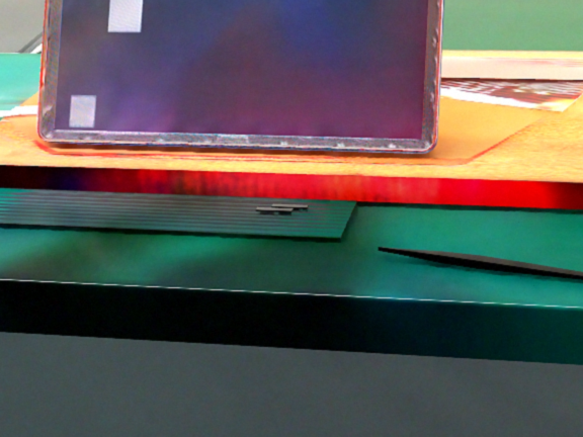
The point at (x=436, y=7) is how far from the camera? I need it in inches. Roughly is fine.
~30 in
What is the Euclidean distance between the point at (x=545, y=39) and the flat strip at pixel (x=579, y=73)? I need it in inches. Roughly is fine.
~10 in
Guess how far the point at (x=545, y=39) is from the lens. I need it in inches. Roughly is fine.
~45 in
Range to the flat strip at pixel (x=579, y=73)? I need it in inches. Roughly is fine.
~36 in
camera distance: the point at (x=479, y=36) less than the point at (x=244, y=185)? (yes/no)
no
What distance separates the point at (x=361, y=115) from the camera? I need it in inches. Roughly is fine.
~31 in
